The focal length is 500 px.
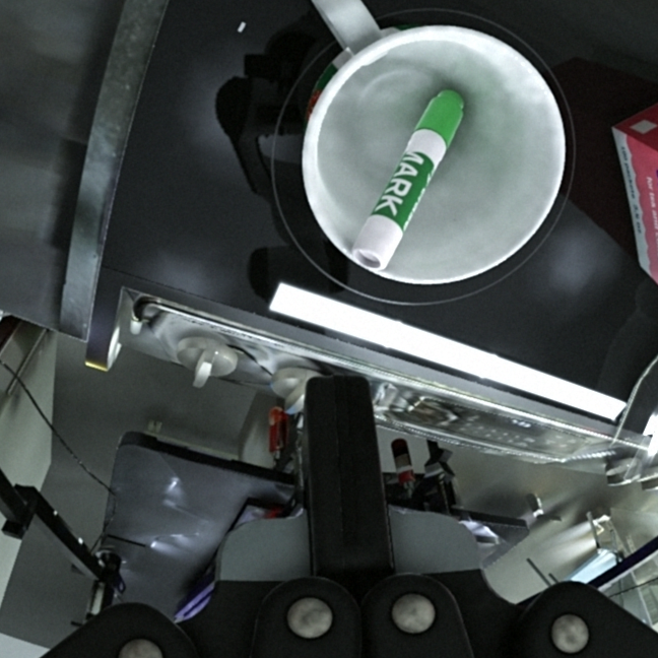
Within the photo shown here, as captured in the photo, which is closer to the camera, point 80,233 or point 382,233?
point 382,233

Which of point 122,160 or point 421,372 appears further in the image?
point 421,372

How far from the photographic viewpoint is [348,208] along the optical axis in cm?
26.6

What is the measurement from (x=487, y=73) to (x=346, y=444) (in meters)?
0.23

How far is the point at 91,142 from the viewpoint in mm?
275

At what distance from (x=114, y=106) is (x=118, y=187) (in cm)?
5.3

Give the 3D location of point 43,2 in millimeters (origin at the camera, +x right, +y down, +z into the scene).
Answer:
(-166, -196, 216)

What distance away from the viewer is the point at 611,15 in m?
0.24

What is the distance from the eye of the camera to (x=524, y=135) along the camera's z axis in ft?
0.75

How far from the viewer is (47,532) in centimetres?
49.4

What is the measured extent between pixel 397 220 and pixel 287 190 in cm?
10.7

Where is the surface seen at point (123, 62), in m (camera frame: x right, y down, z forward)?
(-0.119, -0.158, 0.247)

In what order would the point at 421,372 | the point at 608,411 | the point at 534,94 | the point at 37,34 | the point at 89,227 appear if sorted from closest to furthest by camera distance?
the point at 534,94 → the point at 37,34 → the point at 89,227 → the point at 421,372 → the point at 608,411

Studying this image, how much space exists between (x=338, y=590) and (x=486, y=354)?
0.37 meters

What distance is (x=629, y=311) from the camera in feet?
1.24

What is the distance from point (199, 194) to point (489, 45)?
7.73 inches

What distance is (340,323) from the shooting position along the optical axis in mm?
366

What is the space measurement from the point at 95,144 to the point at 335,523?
0.973 ft

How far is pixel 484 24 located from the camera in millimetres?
243

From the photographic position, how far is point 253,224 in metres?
0.31

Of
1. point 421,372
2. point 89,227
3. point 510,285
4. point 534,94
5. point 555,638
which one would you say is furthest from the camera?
point 421,372

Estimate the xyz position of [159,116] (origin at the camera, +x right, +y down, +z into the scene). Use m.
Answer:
(-0.099, -0.127, 0.265)

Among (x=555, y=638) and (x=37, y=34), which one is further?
(x=37, y=34)
